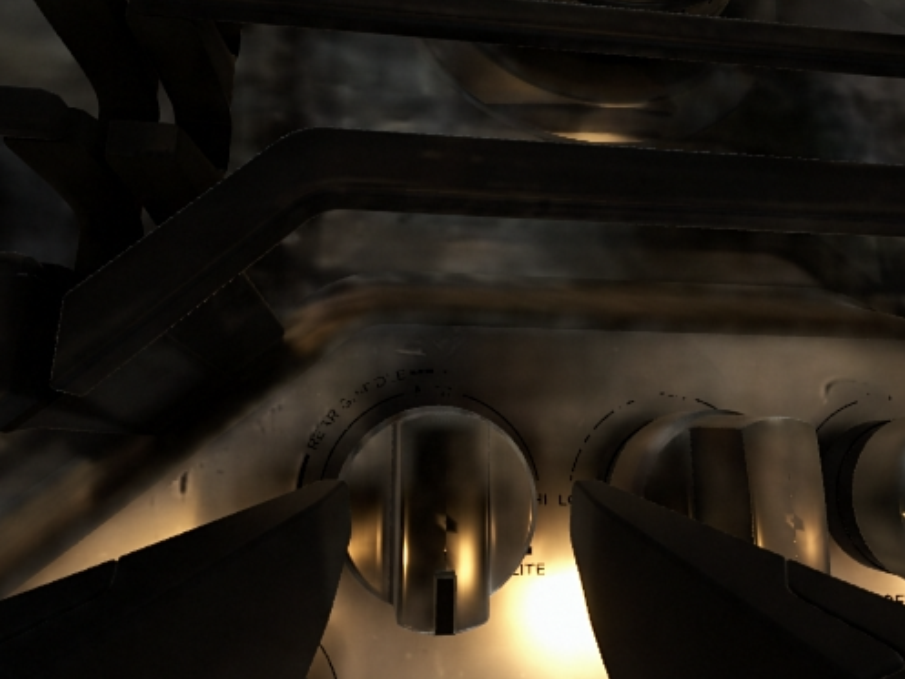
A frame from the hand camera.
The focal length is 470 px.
the hob grate at (199, 255) forward distance from tips along the tool axis (cm) ... 2.2
the hob grate at (199, 255) lateral displacement from the gripper axis (cm) ... left: 5.0
claw tip to point (366, 50) distance (cm) ... 18.2
claw tip to point (434, 82) distance (cm) ... 16.8
